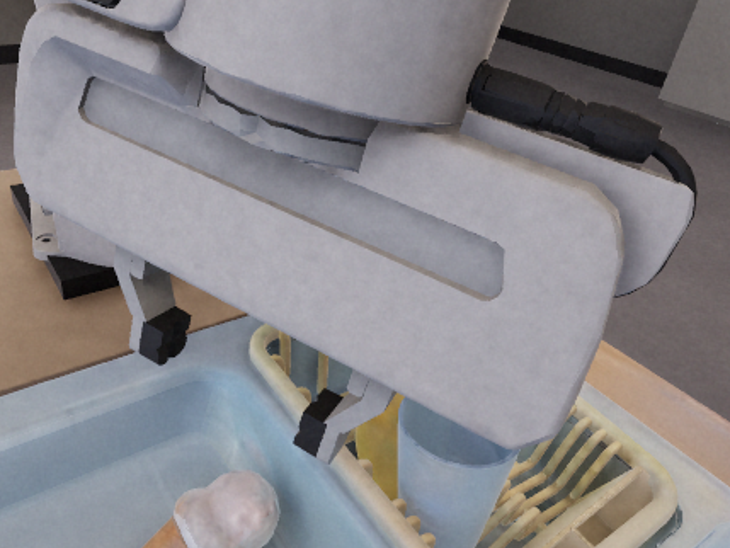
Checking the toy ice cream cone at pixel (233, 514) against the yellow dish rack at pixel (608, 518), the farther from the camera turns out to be the yellow dish rack.
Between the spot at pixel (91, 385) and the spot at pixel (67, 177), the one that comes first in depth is the spot at pixel (67, 177).
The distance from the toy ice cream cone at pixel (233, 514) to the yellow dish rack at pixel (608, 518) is 18.0 cm.
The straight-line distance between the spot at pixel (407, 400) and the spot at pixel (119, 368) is 14.7 cm.
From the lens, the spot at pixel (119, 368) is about 29.1 cm away.
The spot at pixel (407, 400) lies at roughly 25.0 cm from the camera.
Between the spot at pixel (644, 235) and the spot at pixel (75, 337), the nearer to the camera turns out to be the spot at pixel (644, 235).
